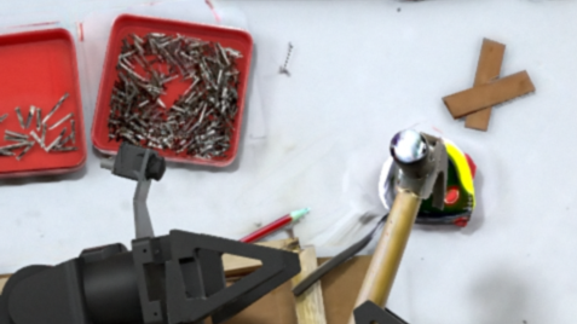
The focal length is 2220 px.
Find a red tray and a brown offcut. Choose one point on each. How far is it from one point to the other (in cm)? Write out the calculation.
Red tray: pixel (29, 75), depth ≈ 179.9 cm
Brown offcut: pixel (506, 90), depth ≈ 181.3 cm
Gap in the image plane ≈ 38.7 cm
Depth gap = 181.3 - 179.9 = 1.4 cm
Total distance = √(gap in the image plane² + depth gap²) = √(38.7² + 1.4²) = 38.7 cm
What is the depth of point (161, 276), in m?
1.600
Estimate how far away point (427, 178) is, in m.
1.571
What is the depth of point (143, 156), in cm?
159.3
